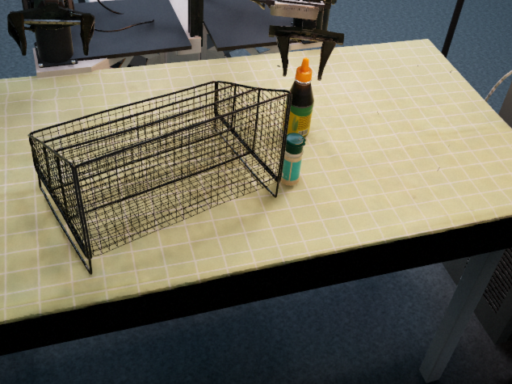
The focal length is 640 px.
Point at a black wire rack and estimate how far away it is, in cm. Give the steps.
Position in the image: (71, 227)
Opposite edges: (49, 206), (286, 136)
Apparent size = sqrt((286 - 49)^2 + (206 - 136)^2) = 247 px
Physical size ≈ 40.3 cm
Distance = focal length * physical size / apparent size = 640 * 40.3 / 247 = 104.4 cm
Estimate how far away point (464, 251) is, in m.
1.228
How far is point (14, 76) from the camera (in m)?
2.554
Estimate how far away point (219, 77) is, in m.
1.428
